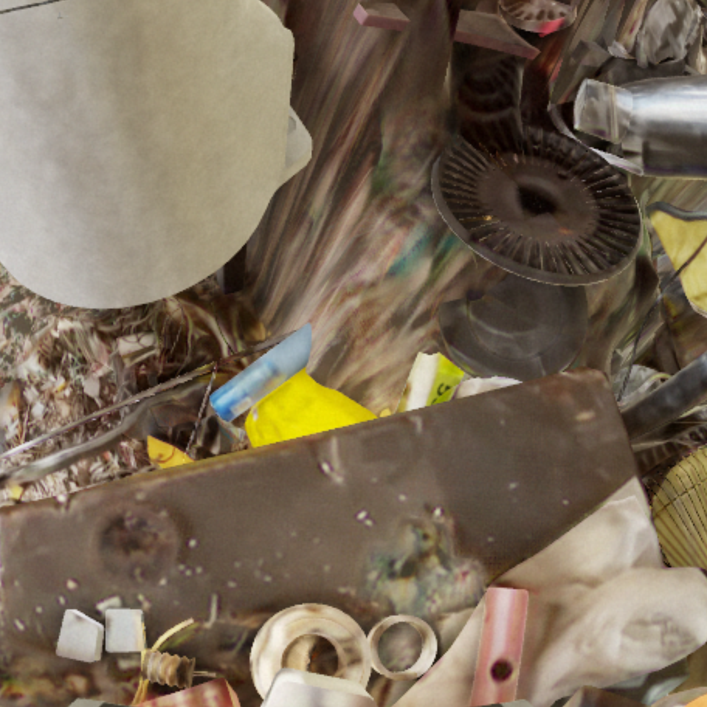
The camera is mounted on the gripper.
Estimate depth: the metal cylinder at column 655, row 117. No need to be exact.
=> 41 centimetres or so.
How far does the camera sit from the dark slotted disc at column 541, row 234? No need to be exact.
=> Roughly 43 centimetres.
Estimate the camera's range to the spot at pixel column 61, row 131. No need to be exact.
=> Roughly 12 centimetres from the viewpoint.
what depth is the spot at pixel column 298, row 355 at
No need to be exact.
=> The spot at pixel column 298, row 355 sits about 60 centimetres away.
